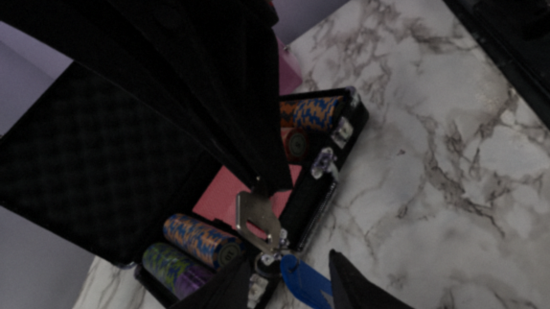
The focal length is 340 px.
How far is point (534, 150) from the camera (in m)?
0.25
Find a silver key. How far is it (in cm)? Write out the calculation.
Location: (260, 210)
Edge pixels: (246, 190), (268, 255)
Size in pixels = √((268 - 246)² + (255 - 190)²) = 69 px
Real size ≈ 2.7 cm
Depth = focal length · real size / size in pixels = 340 · 2.7 / 69 = 13.3 cm
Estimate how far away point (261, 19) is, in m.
0.16
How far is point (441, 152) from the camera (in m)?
0.30
